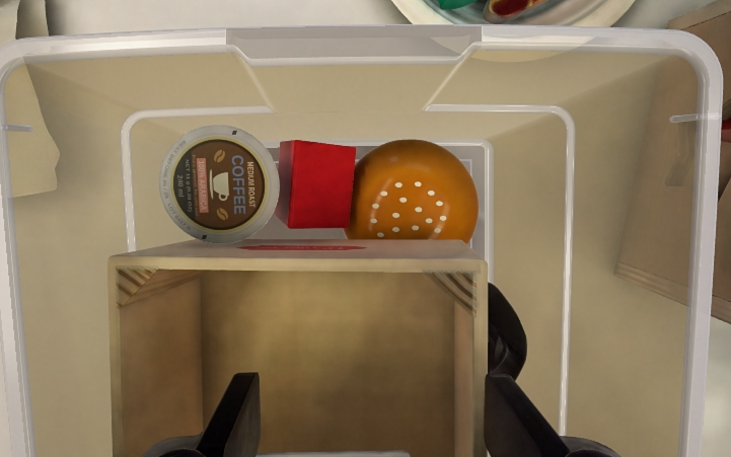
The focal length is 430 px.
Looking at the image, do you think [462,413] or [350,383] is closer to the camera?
[462,413]

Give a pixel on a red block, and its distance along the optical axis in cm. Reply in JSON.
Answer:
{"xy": [323, 202], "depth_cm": 19.5}

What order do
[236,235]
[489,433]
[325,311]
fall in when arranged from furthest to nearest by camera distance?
1. [325,311]
2. [236,235]
3. [489,433]

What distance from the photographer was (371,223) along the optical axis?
0.686 ft

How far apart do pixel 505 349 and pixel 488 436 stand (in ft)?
0.240

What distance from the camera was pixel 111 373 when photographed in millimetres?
151

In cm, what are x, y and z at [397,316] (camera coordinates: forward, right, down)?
(19.8, 1.4, 4.0)

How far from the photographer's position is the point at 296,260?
0.140 metres

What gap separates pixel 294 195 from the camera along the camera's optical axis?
185 millimetres

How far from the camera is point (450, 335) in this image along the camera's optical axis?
0.196 metres

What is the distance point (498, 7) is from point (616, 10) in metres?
0.058

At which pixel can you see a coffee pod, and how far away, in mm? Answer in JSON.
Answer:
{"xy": [210, 188], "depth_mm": 176}

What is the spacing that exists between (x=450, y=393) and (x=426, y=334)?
0.028 m

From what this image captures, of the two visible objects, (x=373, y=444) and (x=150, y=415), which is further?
(x=373, y=444)

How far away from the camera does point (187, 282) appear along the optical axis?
194 millimetres

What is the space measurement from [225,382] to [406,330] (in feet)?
0.304

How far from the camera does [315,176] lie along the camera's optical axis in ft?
0.624

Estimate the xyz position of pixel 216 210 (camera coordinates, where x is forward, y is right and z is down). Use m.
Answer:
(0.177, -0.064, -0.008)

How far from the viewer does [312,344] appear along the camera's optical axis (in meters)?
0.203
